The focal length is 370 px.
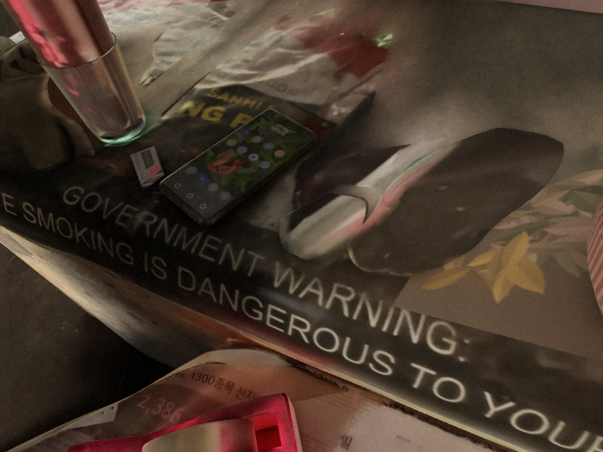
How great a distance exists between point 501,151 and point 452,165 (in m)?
0.06

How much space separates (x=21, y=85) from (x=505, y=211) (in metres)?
0.50

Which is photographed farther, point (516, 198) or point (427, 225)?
point (516, 198)

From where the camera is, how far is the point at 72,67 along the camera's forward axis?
332mm

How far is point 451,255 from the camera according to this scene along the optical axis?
1.004 ft

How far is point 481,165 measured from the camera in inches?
12.94

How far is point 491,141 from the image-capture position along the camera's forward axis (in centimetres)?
36.4

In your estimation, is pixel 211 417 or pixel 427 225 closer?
pixel 427 225

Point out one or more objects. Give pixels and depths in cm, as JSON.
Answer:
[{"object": "black mobile phone", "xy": [261, 152], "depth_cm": 38.1}, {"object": "tall glass", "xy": [109, 101], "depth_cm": 37.1}]

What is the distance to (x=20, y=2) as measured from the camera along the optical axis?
289 mm

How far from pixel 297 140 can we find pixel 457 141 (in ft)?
0.54

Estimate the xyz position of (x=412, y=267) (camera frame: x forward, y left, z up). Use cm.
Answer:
(30.1, -9.0, -3.3)

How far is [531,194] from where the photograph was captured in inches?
13.38

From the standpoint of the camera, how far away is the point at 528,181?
1.114 ft

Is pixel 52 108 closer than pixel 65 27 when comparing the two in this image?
No

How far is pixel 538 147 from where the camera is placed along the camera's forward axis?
363mm

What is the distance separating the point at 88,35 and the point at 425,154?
1.086 feet

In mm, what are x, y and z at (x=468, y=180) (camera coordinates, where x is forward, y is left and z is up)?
(316, -142, 38)
